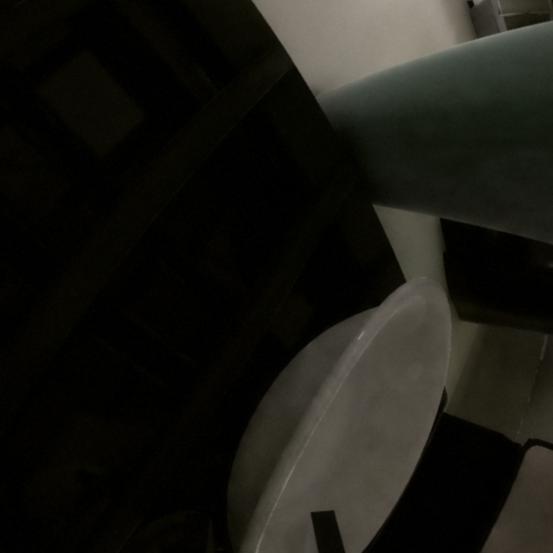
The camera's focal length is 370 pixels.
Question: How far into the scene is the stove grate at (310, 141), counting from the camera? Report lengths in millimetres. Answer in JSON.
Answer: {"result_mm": 122}

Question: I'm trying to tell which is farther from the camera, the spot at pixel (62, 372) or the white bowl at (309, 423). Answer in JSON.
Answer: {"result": "spot at pixel (62, 372)"}

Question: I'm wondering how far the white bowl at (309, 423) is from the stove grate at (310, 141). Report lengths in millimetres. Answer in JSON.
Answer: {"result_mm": 92}

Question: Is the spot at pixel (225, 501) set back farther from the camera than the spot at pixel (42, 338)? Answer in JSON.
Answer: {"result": true}

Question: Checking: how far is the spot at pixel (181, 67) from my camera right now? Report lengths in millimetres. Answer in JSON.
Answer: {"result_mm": 116}

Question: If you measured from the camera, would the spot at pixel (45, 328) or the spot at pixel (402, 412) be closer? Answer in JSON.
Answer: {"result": "spot at pixel (45, 328)"}

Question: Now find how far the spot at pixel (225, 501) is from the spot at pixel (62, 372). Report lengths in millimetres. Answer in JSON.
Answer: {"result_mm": 133}

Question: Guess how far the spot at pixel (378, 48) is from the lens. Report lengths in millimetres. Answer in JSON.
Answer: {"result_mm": 202}

